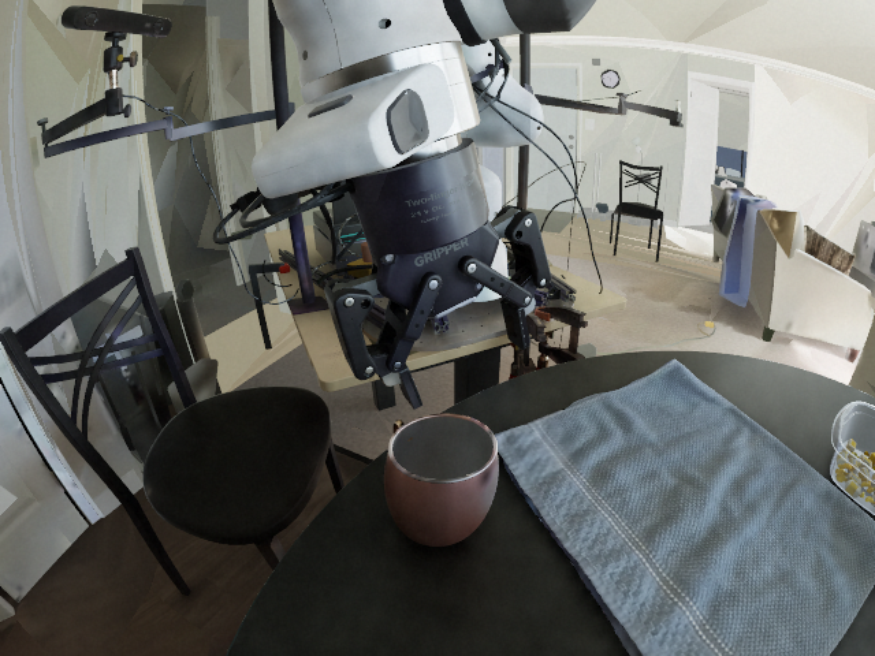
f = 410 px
Work out how far the blue towel is from the camera's viewpoint.
approx. 12.2 inches
With the gripper opened to 6 inches, will the copper mug fit between the fingers?
yes
What's the 3D distance the chair at (275,435) to the copper mug at (447,491)?
approx. 28.2 inches
Is it the copper mug or the chair at (275,435) that's closer to the camera?
the copper mug
